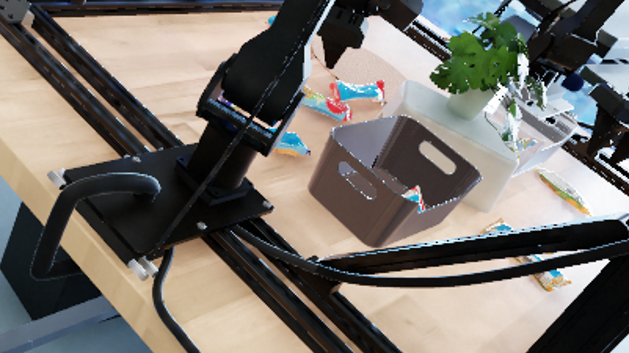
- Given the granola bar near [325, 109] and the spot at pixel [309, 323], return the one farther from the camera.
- the granola bar near [325, 109]
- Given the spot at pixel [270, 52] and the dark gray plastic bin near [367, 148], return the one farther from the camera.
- the dark gray plastic bin near [367, 148]
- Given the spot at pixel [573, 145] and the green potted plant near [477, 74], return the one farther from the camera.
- the spot at pixel [573, 145]
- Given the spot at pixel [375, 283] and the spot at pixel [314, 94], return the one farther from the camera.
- the spot at pixel [314, 94]
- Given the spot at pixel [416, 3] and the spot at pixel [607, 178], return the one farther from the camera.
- the spot at pixel [607, 178]
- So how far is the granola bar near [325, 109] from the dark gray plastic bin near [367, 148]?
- ~13.2 cm
